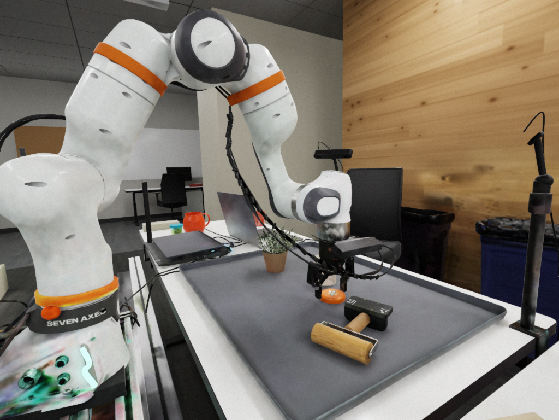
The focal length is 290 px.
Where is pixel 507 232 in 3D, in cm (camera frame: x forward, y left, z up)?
(166.7, -132.6, -13.2)

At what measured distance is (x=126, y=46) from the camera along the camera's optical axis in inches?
17.45

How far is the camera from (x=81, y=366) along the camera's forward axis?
0.469 metres

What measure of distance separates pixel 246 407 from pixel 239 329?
22.2cm

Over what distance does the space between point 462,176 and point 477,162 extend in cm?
14.5

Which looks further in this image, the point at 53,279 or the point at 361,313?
the point at 361,313

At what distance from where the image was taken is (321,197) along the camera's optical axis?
0.663 metres

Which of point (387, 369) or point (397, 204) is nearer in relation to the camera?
point (387, 369)

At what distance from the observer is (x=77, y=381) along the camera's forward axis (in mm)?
469

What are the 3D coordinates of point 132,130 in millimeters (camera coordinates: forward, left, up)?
(481, 246, 132)

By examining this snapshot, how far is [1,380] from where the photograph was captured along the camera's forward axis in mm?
433

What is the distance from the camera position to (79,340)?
46.6cm

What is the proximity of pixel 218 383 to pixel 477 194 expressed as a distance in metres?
2.283

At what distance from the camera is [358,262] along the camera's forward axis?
109.6 centimetres

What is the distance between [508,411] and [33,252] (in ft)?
2.529

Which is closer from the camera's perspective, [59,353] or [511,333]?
[59,353]

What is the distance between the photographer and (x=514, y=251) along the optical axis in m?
1.661
